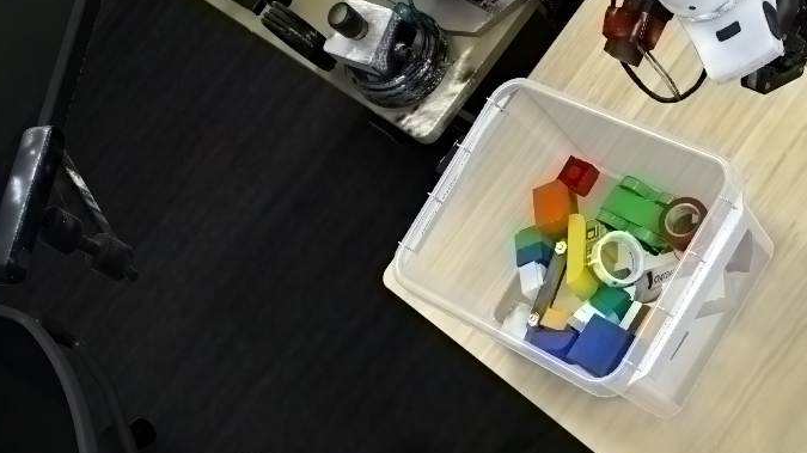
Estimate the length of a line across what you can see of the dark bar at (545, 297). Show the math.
Actual size ~ 10.3 cm
Edge pixels: (533, 332), (567, 237)
Size in the image = sqrt((567 - 533)**2 + (332 - 237)**2) = 101 px
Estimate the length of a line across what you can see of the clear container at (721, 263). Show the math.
Actual size ~ 32.5 cm
Edge pixels: (450, 161), (736, 317)
Size in the image = sqrt((736 - 450)**2 + (317 - 161)**2) = 326 px
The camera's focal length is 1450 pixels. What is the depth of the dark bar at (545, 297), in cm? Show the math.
Distance = focal length * actual size / size in the image = 1450 * 10.3 / 101 = 147.9 cm
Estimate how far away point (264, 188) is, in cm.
313.9
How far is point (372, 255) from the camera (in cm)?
289.7
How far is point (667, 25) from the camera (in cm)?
157.5
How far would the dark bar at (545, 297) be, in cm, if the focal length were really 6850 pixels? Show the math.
Distance = focal length * actual size / size in the image = 6850 * 10.3 / 101 = 698.6 cm
